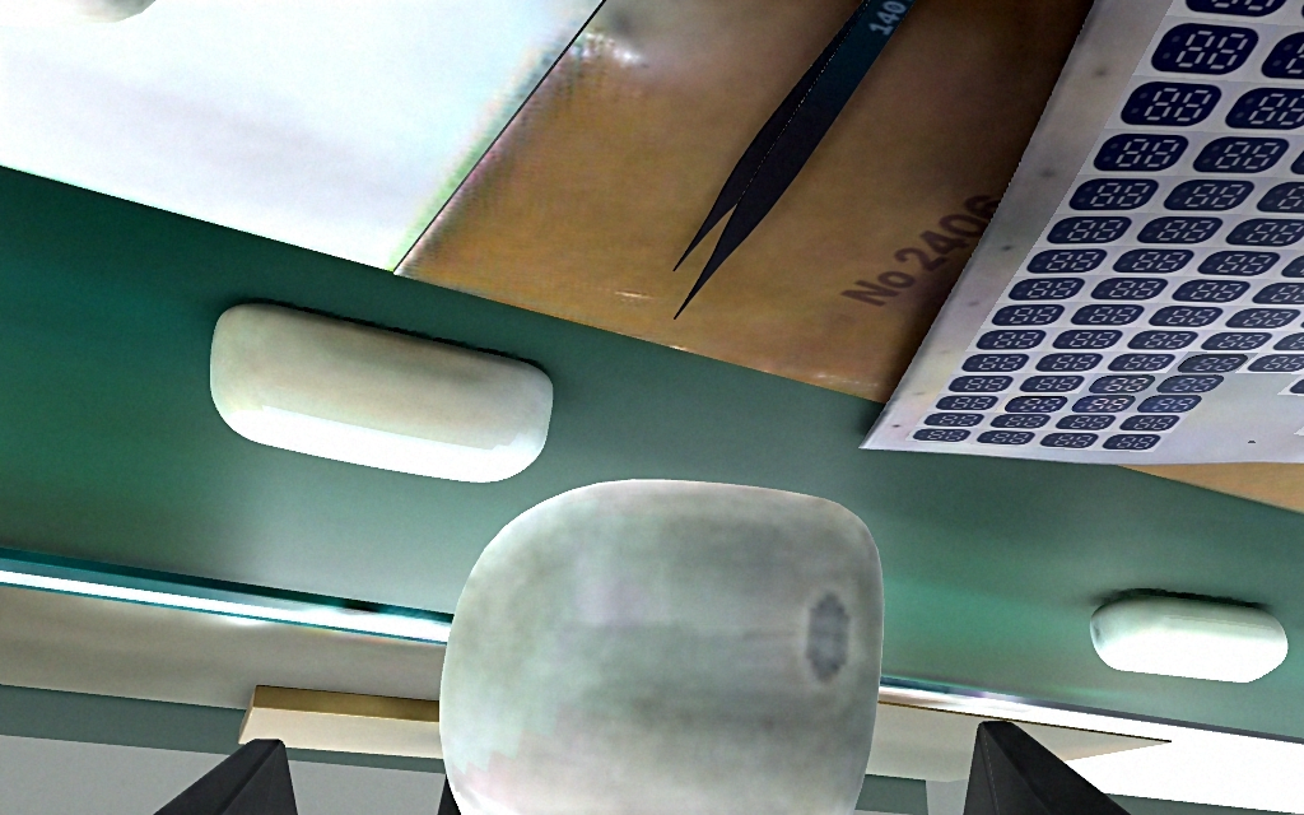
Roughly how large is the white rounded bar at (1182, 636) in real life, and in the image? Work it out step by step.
Actual span ≈ 10.4 cm
Edge pixels: (1090, 627), (1287, 648)
Apparent span = √((1287 - 1090)² + (648 - 627)²) = 198 px
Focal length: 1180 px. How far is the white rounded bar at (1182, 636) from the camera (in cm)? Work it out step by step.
Distance = focal length · actual span / apparent span = 1180 · 10.4 / 198 = 62.0 cm
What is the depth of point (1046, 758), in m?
0.099
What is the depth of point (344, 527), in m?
0.546
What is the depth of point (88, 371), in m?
0.405
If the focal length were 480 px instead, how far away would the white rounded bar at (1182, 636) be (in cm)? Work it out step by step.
Distance = focal length · actual span / apparent span = 480 · 10.4 / 198 = 25.2 cm
